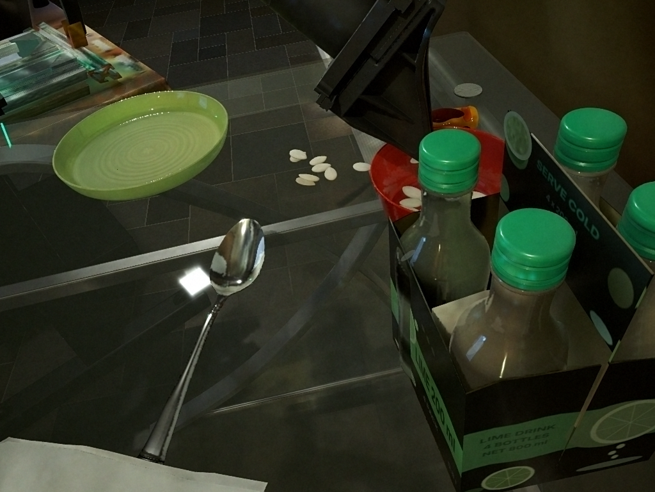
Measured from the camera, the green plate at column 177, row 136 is 56.1cm away.
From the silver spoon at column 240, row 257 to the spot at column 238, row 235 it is 1.8cm.
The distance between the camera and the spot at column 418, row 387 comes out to 30.2cm.
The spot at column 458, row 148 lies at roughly 20.9cm from the camera.
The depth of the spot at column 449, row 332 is 24.7cm.
